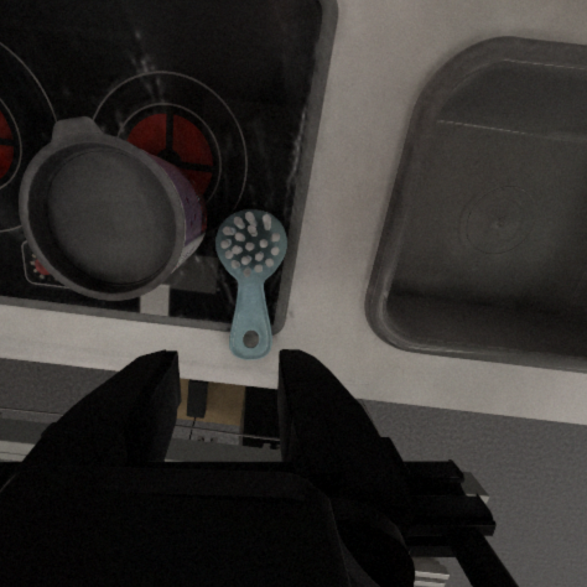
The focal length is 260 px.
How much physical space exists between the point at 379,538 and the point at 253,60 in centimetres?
17.6

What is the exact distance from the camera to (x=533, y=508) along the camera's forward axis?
1.39m

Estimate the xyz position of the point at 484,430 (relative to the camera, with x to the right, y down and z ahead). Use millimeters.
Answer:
(690, 492, 1193)

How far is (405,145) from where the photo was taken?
0.15 metres

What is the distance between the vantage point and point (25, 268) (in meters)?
0.14

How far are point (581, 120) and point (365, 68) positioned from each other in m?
0.17

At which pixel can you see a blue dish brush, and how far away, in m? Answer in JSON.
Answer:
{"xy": [261, 249], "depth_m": 0.143}

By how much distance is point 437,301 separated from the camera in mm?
264

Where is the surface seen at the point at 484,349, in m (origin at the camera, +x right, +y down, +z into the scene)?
(0.123, 0.033, 0.205)

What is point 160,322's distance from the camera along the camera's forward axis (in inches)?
6.41

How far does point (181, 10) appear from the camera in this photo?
0.341ft

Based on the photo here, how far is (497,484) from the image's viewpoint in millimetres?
1315

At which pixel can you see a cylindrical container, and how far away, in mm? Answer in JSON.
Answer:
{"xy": [191, 211], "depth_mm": 105}

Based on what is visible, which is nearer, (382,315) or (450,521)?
(450,521)

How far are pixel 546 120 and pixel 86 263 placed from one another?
1.021 feet

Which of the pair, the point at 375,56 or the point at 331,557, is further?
the point at 375,56

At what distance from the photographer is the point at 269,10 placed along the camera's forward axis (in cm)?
11.1

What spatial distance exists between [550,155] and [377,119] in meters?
0.18

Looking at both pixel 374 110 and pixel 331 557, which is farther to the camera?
pixel 374 110
